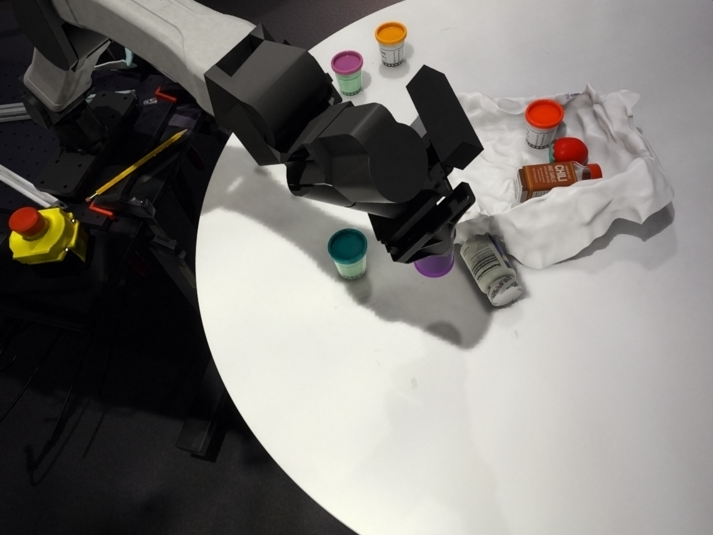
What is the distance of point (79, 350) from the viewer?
5.249 ft

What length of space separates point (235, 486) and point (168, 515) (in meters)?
0.161

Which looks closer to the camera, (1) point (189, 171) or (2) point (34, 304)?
(2) point (34, 304)

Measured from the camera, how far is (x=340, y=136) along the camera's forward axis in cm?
41.2

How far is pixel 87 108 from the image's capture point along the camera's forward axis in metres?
0.841

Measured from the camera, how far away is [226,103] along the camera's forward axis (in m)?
0.449

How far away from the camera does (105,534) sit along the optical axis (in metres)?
1.344

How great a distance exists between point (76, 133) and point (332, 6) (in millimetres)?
1674

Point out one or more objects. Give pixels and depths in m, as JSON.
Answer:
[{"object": "stop button", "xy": [48, 250], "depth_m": 0.755}, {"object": "white plastic bottle", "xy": [480, 257], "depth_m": 0.723}, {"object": "yellow-orange lid container", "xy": [390, 56], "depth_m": 0.963}, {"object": "pink lid container", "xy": [350, 83], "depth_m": 0.935}]

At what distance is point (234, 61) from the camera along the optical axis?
1.493 feet

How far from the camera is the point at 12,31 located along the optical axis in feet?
3.728

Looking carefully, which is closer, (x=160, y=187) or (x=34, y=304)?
(x=34, y=304)

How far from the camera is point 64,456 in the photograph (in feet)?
4.754

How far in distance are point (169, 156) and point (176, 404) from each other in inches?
31.05

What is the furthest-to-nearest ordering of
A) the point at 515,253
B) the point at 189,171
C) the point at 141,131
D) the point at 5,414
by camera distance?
the point at 189,171 > the point at 5,414 > the point at 141,131 > the point at 515,253

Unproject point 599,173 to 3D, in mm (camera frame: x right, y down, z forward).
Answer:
(315, -123, 768)

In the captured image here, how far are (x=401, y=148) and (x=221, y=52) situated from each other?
154mm

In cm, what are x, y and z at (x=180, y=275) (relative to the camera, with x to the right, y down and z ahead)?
(-34.6, 1.6, 116.6)
